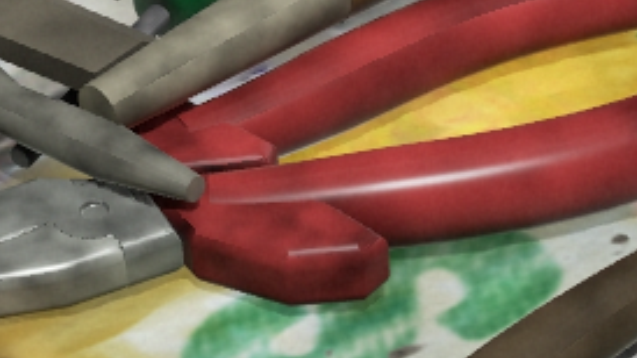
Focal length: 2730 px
> Looking at this photo, what's the depth of the red handled pliers seen at (x=614, y=163)? I need it in cm. Number only.
49.4
> Tell me the distance between the red handled pliers seen at (x=614, y=163) and the spot at pixel (x=145, y=196). I need it in cm. Number only.
8.5
> What's the camera depth reading for the spot at pixel (x=119, y=154)? I need it in cm. Number only.
49.1
> Based on this photo, what's the distance between the spot at pixel (x=449, y=338) and the spot at pixel (x=535, y=335)? I need it in cm. Number only.
3.5
